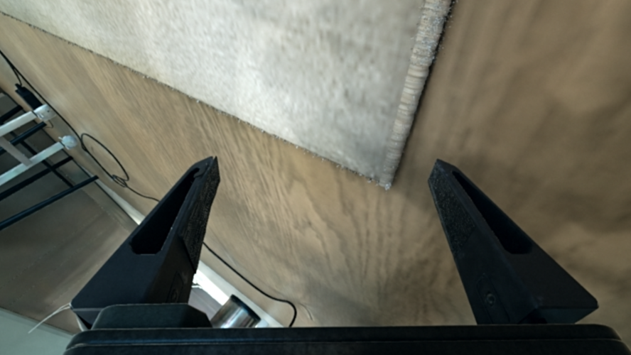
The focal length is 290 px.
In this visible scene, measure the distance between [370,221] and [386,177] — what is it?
2.64 inches

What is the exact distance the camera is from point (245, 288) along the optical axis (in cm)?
101.0

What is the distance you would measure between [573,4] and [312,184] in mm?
192

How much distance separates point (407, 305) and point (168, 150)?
401mm

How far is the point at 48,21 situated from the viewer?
0.355 meters

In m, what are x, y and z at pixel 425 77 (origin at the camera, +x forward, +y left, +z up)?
(0.130, -0.048, 0.044)

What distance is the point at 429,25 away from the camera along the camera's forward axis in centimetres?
11.3

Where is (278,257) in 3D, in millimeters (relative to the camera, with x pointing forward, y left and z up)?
(479, 62, -135)

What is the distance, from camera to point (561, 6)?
9.5 centimetres

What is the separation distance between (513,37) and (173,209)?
0.448 ft

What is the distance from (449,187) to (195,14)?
0.599 ft

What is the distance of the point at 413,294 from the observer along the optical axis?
28.1 cm

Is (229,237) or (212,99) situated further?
(229,237)

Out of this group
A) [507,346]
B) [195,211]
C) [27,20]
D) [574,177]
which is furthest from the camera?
[27,20]

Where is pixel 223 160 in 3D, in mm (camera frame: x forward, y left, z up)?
(341, 110, 19)

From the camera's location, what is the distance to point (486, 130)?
13.4 centimetres

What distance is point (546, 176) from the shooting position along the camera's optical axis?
0.434 ft

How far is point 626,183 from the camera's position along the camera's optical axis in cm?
11.6

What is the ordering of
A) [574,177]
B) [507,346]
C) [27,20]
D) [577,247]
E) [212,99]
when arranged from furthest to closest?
1. [27,20]
2. [212,99]
3. [577,247]
4. [574,177]
5. [507,346]

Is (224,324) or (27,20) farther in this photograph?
(224,324)

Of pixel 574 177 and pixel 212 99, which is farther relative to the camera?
pixel 212 99

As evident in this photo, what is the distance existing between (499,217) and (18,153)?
1259mm

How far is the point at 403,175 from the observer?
0.183 meters
